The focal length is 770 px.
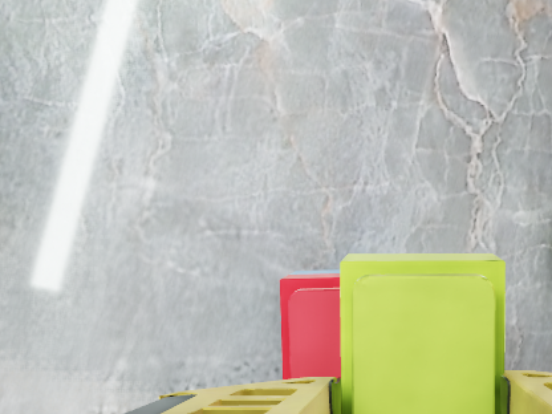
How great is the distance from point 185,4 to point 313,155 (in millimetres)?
59

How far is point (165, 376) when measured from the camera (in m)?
0.240

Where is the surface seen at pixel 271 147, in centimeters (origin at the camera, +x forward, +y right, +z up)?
(23.8, -0.1, 1.8)

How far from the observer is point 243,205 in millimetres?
238

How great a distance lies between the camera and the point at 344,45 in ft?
0.773

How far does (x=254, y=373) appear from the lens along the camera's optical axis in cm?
23.6

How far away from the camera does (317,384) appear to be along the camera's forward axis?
138mm

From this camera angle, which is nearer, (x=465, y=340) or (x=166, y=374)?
(x=465, y=340)

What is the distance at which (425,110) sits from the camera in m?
0.232

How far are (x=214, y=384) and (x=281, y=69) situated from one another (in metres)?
0.098

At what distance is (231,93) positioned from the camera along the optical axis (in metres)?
0.240

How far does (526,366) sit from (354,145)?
0.283 feet

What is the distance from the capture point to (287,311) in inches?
7.75

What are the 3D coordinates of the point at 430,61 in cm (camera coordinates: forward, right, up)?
(23.2, 4.7, 4.4)

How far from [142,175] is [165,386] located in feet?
0.210
